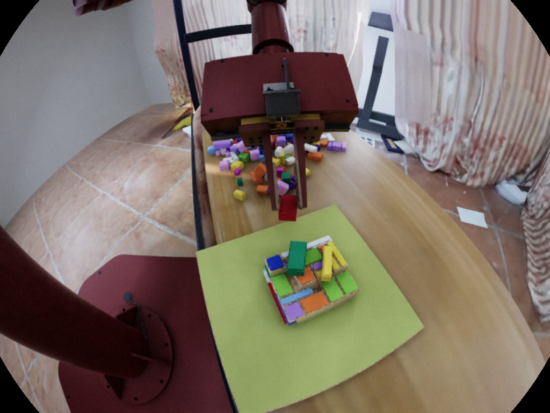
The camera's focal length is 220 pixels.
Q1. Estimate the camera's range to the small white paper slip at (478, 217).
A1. 799 millimetres.

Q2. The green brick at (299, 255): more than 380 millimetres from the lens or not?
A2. No.

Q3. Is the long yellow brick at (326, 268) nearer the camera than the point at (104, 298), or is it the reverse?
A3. The long yellow brick at (326, 268).

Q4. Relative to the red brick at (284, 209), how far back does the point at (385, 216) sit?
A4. 76 millimetres.

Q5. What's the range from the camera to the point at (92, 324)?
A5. 219 millimetres.

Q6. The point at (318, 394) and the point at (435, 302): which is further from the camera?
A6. The point at (435, 302).

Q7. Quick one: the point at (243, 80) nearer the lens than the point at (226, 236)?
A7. Yes.

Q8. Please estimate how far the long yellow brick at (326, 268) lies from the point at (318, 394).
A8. 116 millimetres.

